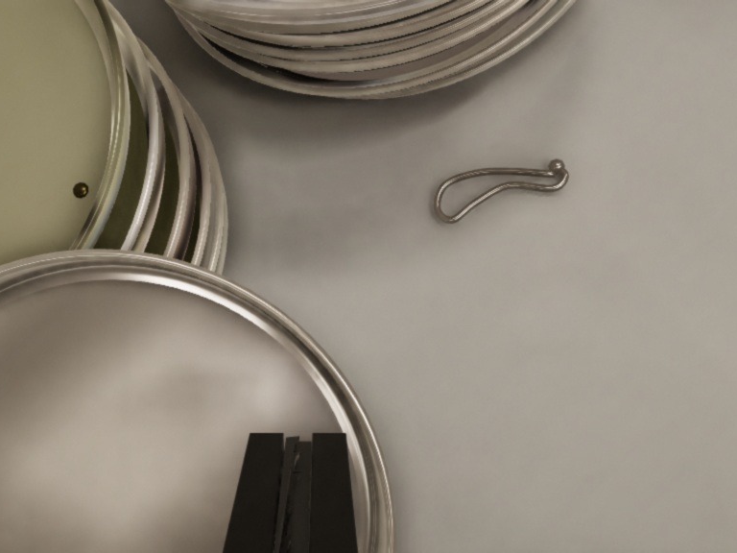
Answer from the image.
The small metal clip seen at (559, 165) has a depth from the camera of 24 cm.
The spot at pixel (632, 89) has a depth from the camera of 25 cm.
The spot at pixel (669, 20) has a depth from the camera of 25 cm.
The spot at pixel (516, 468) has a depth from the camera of 22 cm.
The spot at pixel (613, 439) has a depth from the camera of 22 cm.
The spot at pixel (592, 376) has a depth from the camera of 23 cm.
